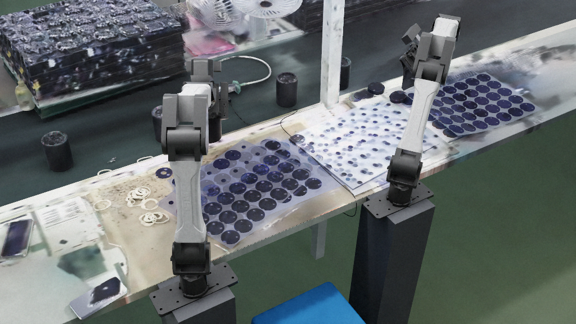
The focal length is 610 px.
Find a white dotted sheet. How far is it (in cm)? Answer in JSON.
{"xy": [347, 140], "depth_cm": 184.7}
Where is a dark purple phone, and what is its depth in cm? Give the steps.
Location: (17, 230)
Opposite edges: (5, 236), (29, 241)
Size in pixels = √((29 − 5)² + (241 − 236)²) = 25 px
Actual size ≈ 6.4 cm
Distance = focal length × actual size ÷ size in pixels = 610 × 6.4 ÷ 25 = 156.2 cm
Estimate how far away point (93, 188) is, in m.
1.674
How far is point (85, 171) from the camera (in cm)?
176.7
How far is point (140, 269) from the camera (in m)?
1.455
